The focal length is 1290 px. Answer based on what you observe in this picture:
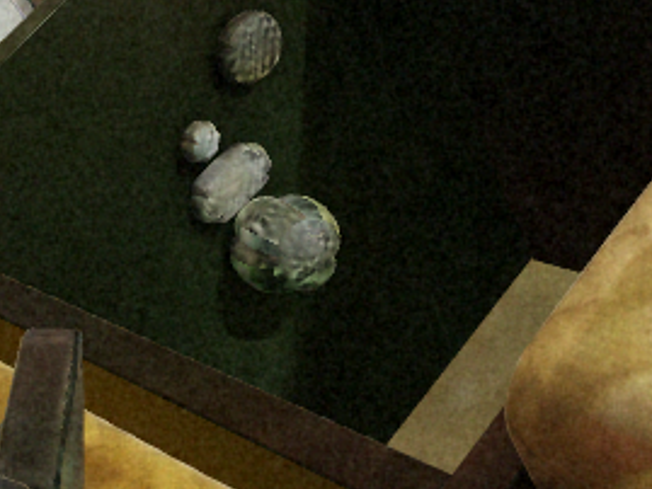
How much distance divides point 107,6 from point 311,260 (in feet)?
0.567

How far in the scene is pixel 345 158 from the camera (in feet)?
2.513

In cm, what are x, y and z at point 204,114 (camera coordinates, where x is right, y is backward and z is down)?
(-6.4, -68.2, -6.8)

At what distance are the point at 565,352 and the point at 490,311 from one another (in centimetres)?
61.5

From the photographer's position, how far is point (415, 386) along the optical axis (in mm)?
865

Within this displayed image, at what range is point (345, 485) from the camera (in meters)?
0.338

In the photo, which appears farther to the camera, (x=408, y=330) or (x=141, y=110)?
(x=408, y=330)

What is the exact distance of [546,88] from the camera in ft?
2.525

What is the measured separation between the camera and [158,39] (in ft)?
2.132

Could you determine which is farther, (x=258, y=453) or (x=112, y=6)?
(x=112, y=6)

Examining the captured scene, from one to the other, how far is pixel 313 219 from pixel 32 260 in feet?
0.527

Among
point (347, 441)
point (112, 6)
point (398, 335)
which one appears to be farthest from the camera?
point (398, 335)

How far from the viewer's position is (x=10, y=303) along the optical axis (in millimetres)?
455

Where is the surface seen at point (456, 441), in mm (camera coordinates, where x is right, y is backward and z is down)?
(87, -861, 132)

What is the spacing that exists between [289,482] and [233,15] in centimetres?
36.6

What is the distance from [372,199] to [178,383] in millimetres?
413

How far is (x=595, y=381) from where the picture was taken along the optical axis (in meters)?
0.286

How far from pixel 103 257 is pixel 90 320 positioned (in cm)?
22.8

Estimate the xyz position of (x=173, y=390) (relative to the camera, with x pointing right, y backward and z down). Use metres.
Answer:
(-0.046, -0.389, 0.045)

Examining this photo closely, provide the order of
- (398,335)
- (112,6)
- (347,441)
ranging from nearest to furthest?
1. (347,441)
2. (112,6)
3. (398,335)

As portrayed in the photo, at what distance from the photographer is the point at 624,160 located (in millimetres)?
774

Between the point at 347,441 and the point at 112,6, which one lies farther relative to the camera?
the point at 112,6

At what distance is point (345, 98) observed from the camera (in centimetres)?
75.5
